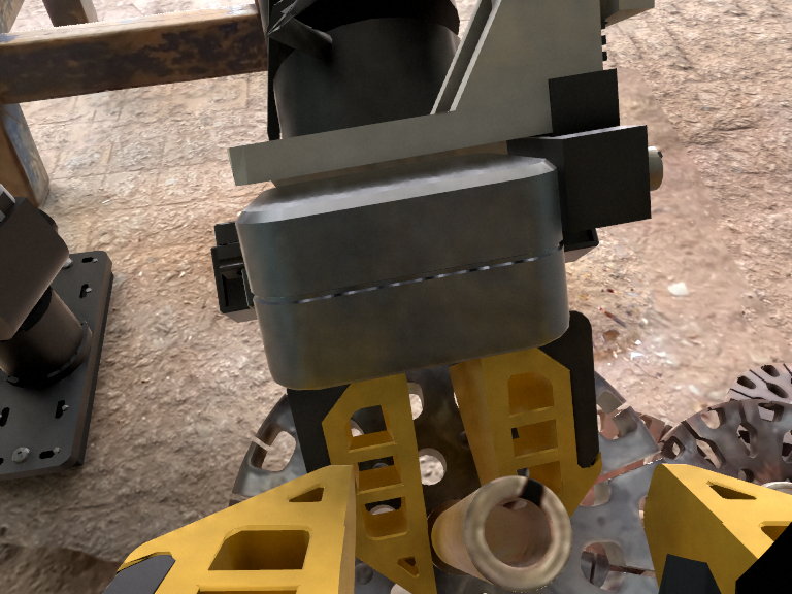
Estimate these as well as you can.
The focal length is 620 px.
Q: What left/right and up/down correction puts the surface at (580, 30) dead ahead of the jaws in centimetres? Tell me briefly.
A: Adjust 0.6 cm to the right and 6.8 cm up.
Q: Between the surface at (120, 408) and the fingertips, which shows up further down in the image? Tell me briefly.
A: In the image, the fingertips appear further down.
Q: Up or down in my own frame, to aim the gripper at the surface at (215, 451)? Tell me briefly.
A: You'd move down.
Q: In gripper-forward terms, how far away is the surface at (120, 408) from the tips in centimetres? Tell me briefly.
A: It's 29.8 cm.
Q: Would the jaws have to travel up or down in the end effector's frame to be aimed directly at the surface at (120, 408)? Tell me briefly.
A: Go down.
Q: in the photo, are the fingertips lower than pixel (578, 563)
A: No.
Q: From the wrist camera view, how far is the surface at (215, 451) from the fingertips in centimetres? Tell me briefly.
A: Around 39.4 cm to the surface at (215, 451).
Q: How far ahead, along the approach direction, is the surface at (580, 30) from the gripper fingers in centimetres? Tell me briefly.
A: Something like 1.3 cm.
